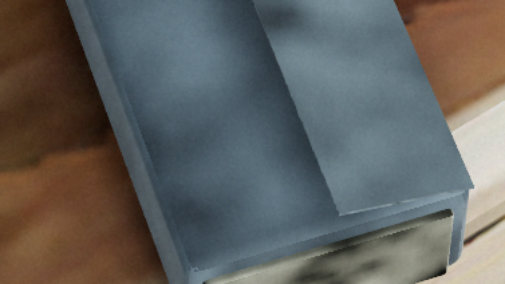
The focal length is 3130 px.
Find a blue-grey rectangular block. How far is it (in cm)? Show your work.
Position in the image: (314, 168)
Edges: (114, 133), (405, 26)
Span in pixels = sqrt((405 - 114)^2 + (133 - 26)^2) = 310 px
True span: about 5.5 cm
Distance = focal length * true span / span in pixels = 3130 * 5.5 / 310 = 55.5 cm
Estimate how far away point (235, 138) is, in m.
0.539
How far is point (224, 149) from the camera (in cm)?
53.7
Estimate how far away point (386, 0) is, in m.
0.555
